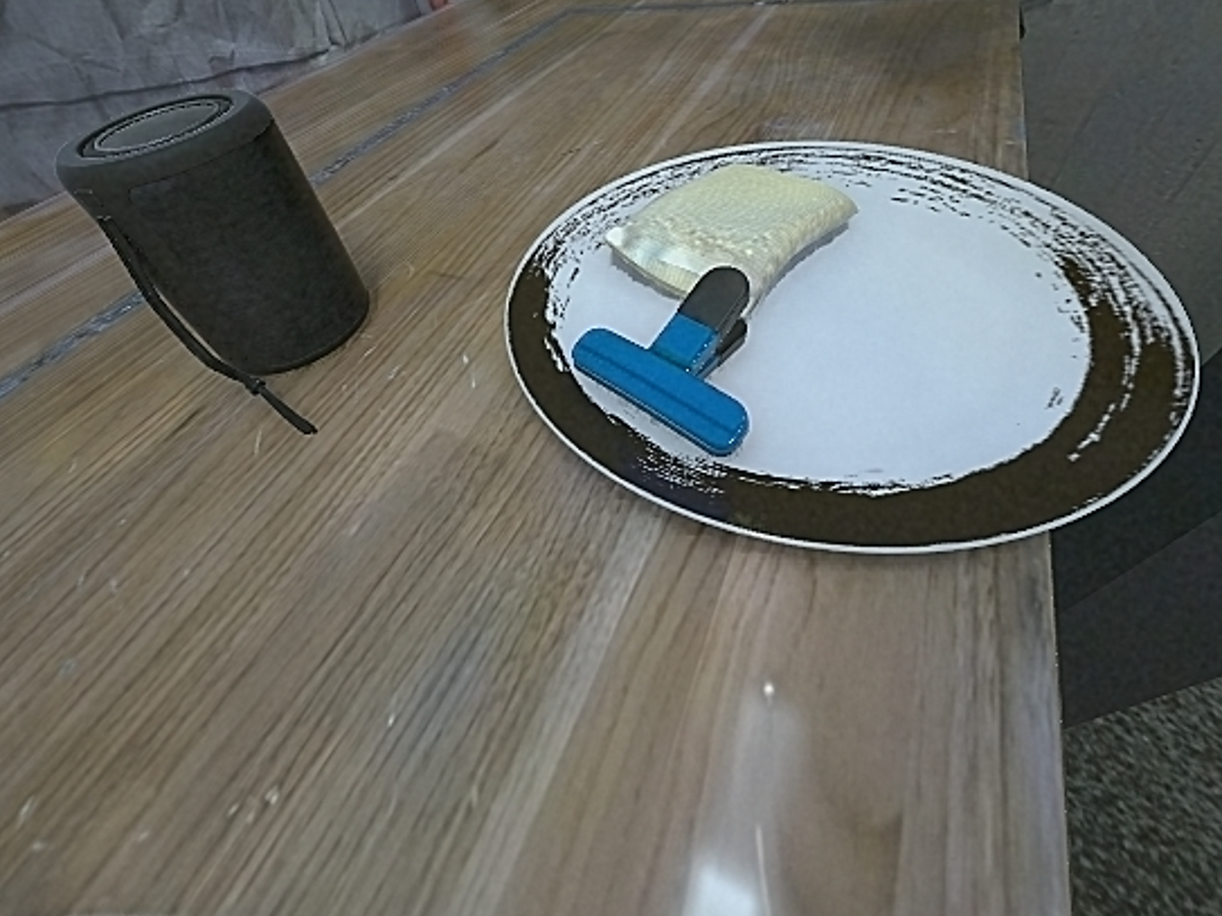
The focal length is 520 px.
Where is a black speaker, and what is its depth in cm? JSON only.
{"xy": [217, 210], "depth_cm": 19.9}
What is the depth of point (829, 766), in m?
0.127
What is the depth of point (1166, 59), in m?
0.618
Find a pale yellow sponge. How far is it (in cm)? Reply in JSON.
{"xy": [766, 223], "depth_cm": 23.5}
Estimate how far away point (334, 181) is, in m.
0.410
